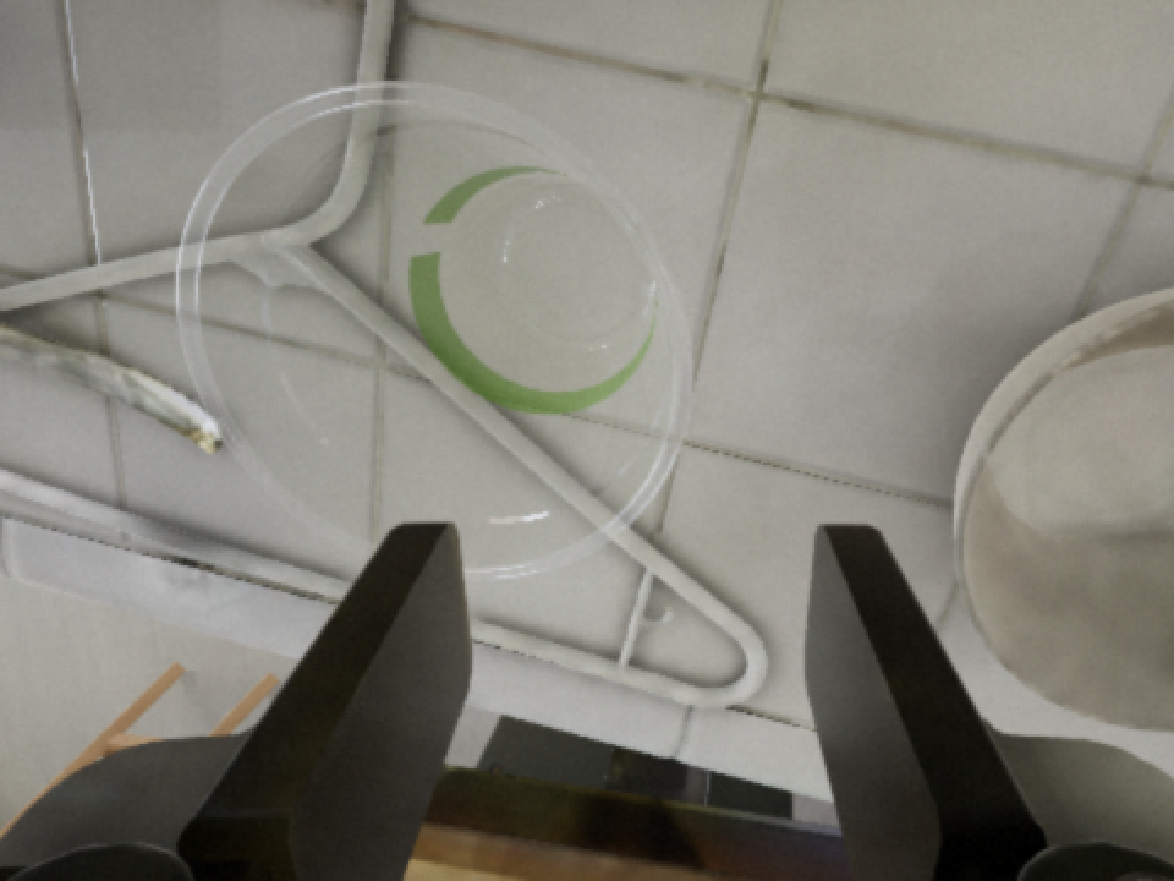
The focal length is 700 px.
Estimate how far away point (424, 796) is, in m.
0.065
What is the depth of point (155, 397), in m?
0.272
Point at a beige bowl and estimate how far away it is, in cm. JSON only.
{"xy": [1172, 485], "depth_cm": 22.8}
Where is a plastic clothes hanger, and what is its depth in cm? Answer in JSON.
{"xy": [328, 588], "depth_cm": 29.0}
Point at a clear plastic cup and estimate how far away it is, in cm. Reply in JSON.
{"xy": [429, 368], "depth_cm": 19.5}
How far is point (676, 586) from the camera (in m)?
0.265
